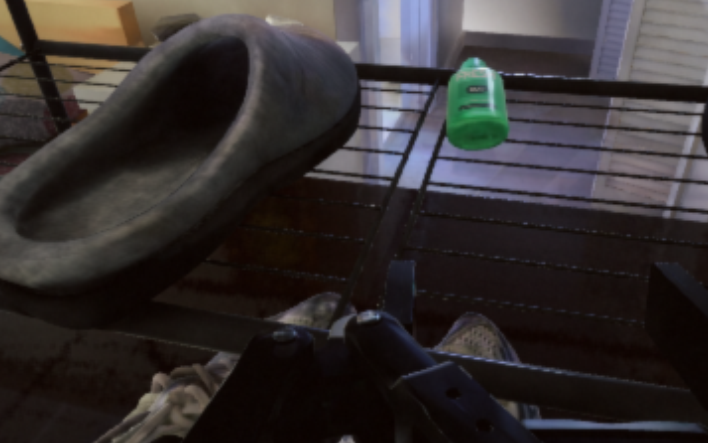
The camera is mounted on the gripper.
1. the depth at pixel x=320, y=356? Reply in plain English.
The photo places pixel x=320, y=356 at a depth of 12.3 centimetres.
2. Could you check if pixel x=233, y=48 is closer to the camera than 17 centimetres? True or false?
false
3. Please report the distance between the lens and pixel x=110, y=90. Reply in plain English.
Pixel x=110, y=90 is at a depth of 109.5 centimetres.
